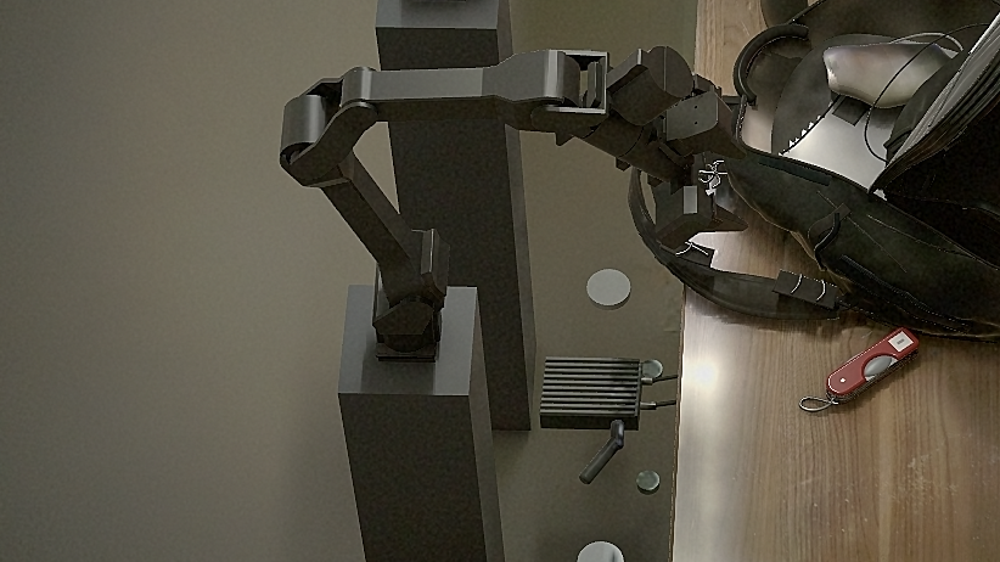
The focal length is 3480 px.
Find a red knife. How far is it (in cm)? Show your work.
Pixel: (904, 352)
Opposite edges: (804, 410), (914, 337)
Size in the image = sqrt((914 - 804)^2 + (410 - 337)^2) = 132 px
Actual size ≈ 14.3 cm
Depth = focal length * actual size / size in the image = 3480 * 14.3 / 132 = 377.0 cm
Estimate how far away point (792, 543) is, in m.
3.58
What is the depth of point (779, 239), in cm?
380.4
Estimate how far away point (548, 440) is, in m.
4.68
